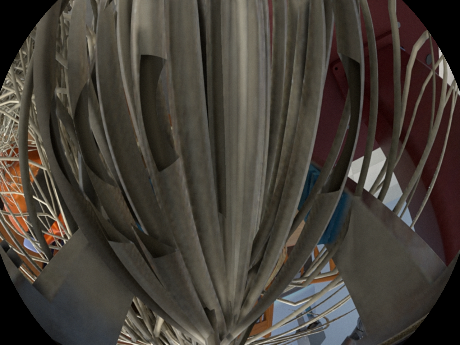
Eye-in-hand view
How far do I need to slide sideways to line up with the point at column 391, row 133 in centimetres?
20.7 to the right
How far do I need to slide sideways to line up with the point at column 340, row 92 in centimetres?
20.9 to the right
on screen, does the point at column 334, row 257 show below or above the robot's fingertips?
below
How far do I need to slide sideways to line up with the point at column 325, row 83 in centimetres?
16.8 to the right
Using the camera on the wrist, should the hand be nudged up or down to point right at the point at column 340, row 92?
up
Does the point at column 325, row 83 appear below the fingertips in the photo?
no
